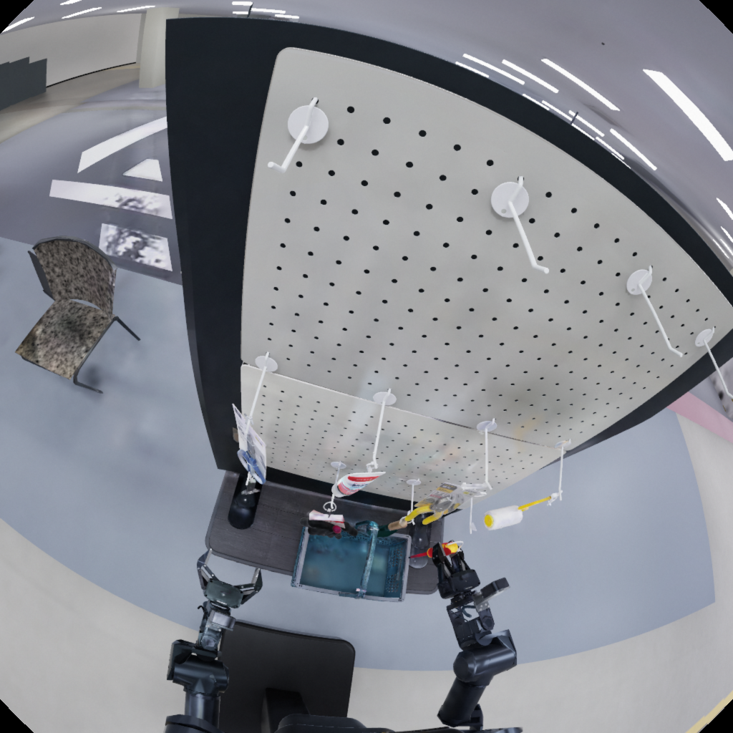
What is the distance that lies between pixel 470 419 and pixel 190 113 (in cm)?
52.8

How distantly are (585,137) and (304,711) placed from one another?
151.7 cm

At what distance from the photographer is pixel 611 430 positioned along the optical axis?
0.539 meters

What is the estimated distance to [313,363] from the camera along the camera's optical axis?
1.477 ft

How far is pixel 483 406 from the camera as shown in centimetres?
47.3

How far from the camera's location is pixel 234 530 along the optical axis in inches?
34.99

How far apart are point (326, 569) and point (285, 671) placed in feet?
2.265

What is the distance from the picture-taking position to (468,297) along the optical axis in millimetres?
330

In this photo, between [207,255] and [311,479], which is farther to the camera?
[311,479]

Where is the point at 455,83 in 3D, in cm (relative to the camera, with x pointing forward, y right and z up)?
(18.7, 6.6, 21.1)

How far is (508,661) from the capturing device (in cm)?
48.3

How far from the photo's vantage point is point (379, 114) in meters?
0.209

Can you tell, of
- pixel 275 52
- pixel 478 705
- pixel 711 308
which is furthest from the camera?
pixel 478 705

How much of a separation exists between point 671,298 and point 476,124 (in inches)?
11.38

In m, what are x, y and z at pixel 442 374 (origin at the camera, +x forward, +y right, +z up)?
(0.430, 0.097, -0.011)

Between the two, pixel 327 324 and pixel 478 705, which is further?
pixel 478 705

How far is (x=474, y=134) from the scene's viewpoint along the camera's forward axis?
20.9 cm
